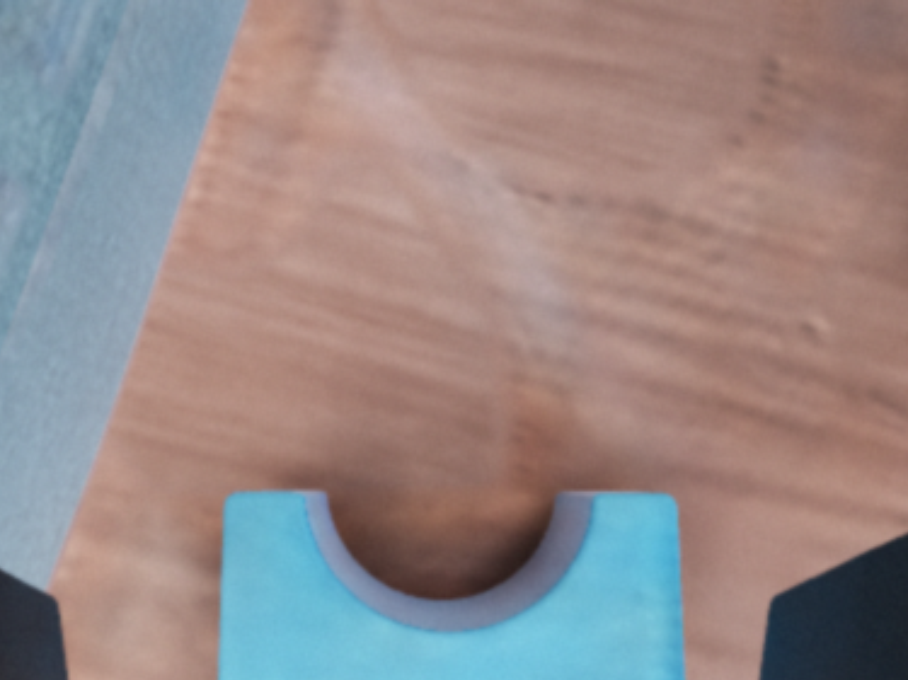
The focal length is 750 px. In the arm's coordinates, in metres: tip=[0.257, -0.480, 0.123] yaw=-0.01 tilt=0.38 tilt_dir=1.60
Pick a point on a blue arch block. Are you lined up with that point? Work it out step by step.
Blue arch block: at (562, 649)
Where the gripper would land: (414, 579)
Error right in the picture ≈ 0.019 m
Error up in the picture ≈ -0.005 m
Picture right, in the arm's axes = (cos(yaw), sin(yaw)) = (cos(-0.01), sin(-0.01)) = (1.000, -0.010)
Picture up, in the arm's axes = (-sin(yaw), cos(yaw)) = (0.010, 1.000)
Move = error right × picture right + error up × picture up = 0.019 × (1.000, -0.010) + (-0.005) × (0.010, 1.000) = (0.019, -0.005) m
Target = tip + move = (0.257, -0.480) + (0.019, -0.005) = (0.276, -0.485) m
Distance to move = √(0.019² + (-0.005)²) = 0.01965 m
Lined up (within 0.02 m)? 0.01965 < 0.02, so yes
